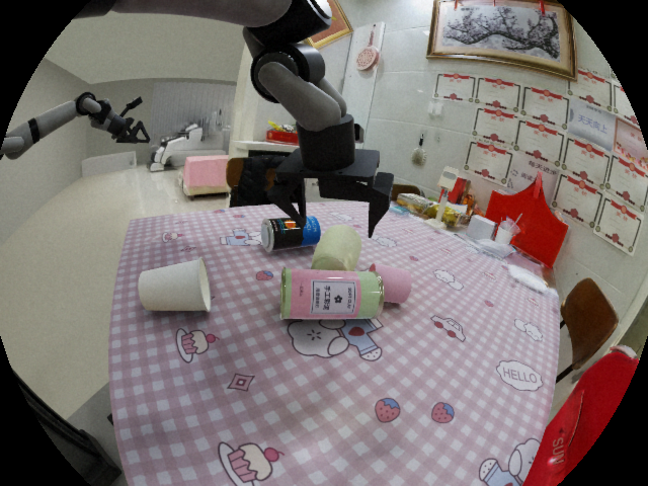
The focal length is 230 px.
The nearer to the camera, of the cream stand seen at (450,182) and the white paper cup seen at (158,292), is the white paper cup.
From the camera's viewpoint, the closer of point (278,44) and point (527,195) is point (278,44).
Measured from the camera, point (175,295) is 238 millimeters away.
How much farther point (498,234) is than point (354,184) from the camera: 515 millimeters.
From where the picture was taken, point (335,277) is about 293 millimeters away.
